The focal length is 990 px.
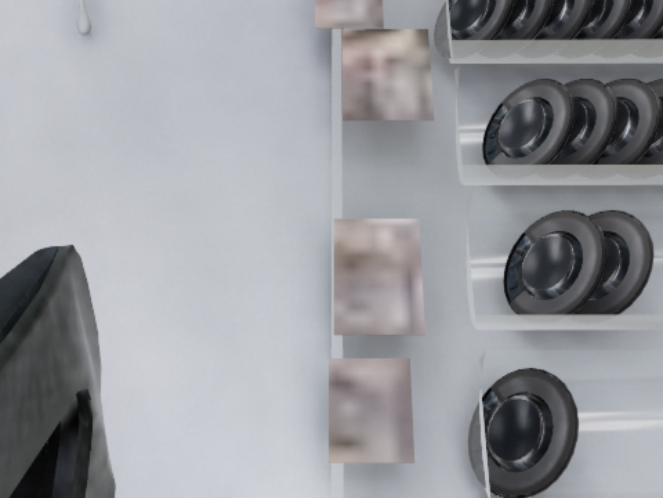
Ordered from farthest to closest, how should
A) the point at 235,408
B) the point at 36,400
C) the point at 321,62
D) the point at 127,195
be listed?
the point at 321,62
the point at 127,195
the point at 235,408
the point at 36,400

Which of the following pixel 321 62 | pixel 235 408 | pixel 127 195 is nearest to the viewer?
pixel 235 408

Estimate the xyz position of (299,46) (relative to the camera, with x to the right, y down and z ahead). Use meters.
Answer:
(-0.011, -0.068, 0.331)

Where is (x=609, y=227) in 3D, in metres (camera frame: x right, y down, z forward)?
(0.074, -0.006, 0.264)

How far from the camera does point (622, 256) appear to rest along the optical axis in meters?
0.256

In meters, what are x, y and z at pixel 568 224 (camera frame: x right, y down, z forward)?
(0.063, -0.006, 0.263)

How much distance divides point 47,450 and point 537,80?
0.237 metres

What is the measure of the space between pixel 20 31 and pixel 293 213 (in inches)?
4.77

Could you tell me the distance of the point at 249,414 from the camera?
10.29 inches

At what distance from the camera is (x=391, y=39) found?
296 millimetres

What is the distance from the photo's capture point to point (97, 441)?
0.081 metres

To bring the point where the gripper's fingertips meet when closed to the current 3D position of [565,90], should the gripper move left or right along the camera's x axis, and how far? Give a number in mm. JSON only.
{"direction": "right", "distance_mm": 62}

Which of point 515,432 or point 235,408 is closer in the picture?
point 515,432

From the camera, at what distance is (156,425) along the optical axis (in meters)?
0.260

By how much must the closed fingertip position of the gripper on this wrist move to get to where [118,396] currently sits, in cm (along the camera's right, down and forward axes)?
(-6.2, 3.4, 18.0)

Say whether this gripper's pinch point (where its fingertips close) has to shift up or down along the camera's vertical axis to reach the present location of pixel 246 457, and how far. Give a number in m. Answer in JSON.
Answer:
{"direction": "down", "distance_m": 0.048}

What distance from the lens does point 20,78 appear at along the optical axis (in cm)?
32.4

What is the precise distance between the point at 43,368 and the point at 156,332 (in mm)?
208

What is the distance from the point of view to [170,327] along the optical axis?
275mm

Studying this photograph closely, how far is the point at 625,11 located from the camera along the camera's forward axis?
0.299 m

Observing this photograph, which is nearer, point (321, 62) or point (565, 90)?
point (565, 90)

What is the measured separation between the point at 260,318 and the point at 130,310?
3.7cm

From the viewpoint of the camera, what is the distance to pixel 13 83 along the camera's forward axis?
32.3 centimetres

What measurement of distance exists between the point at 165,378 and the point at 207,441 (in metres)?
0.022

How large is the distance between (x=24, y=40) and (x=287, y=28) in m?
0.089

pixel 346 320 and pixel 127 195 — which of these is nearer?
pixel 346 320

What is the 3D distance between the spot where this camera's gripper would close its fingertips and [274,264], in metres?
0.202
